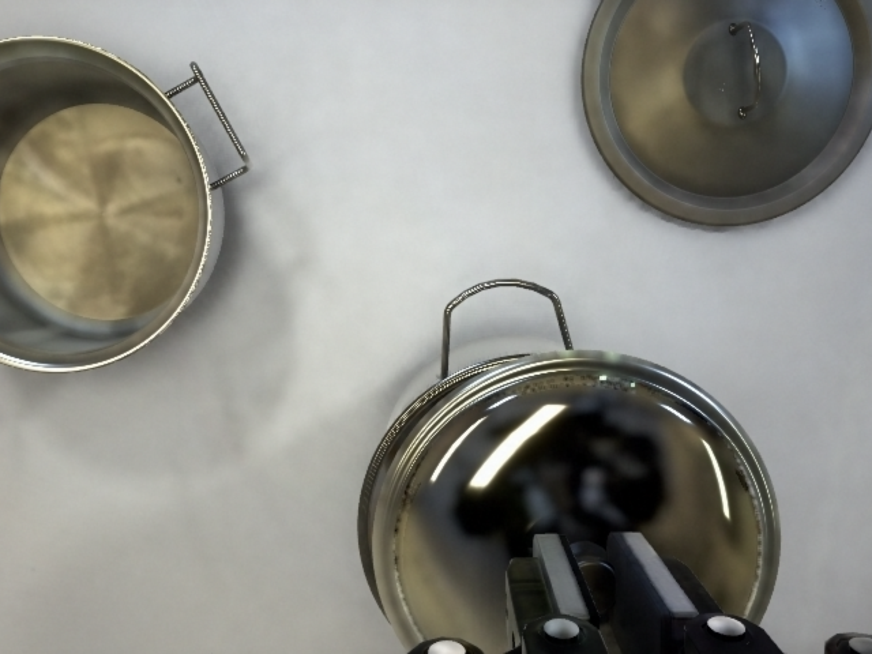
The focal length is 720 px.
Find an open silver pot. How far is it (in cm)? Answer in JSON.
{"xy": [78, 217], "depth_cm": 25.6}
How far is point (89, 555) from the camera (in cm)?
27.2
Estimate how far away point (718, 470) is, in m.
0.158
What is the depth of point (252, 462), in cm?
26.6
